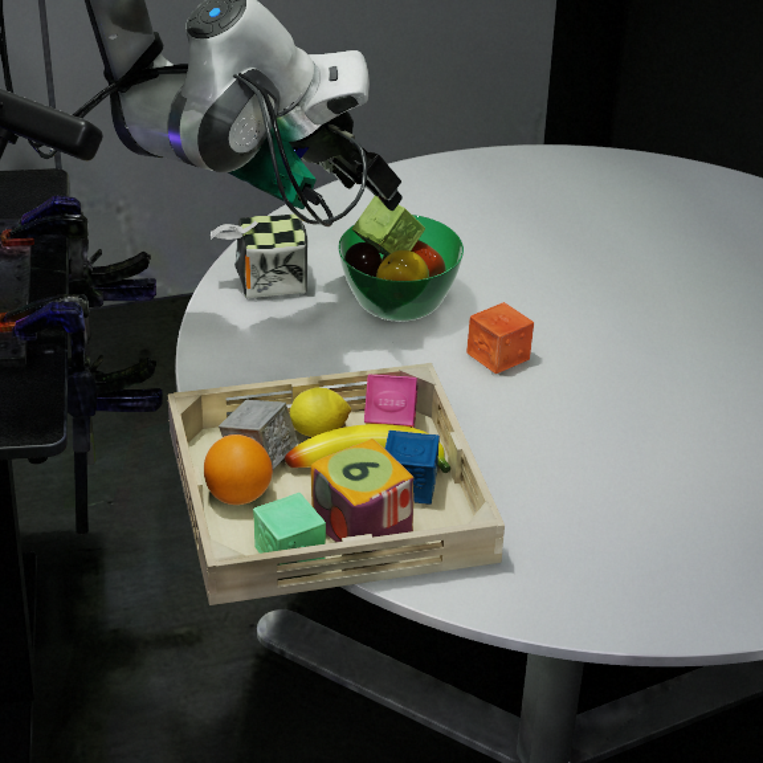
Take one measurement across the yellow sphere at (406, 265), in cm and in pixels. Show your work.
Real size ≈ 5.6 cm
Edge pixels: (380, 265), (426, 265)
Size in pixels = 426 - 380 = 46 px
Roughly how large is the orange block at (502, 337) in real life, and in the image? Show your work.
Real size ≈ 7.6 cm
Edge pixels: (467, 334), (532, 340)
Size in pixels = sqrt((532 - 467)^2 + (340 - 334)^2) = 65 px
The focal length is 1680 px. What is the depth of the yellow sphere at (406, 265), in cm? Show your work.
Distance from the camera = focal length * real size / size in pixels = 1680 * 5.6 / 46 = 204.5 cm
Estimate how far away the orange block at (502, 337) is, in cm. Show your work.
Distance from the camera = focal length * real size / size in pixels = 1680 * 7.6 / 65 = 196.4 cm
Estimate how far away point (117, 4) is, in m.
1.712
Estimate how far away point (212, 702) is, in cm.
254.5
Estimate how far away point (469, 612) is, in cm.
166.1
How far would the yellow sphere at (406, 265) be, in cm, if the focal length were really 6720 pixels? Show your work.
Distance from the camera = focal length * real size / size in pixels = 6720 * 5.6 / 46 = 818.1 cm
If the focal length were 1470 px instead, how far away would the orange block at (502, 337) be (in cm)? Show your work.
Distance from the camera = focal length * real size / size in pixels = 1470 * 7.6 / 65 = 171.9 cm
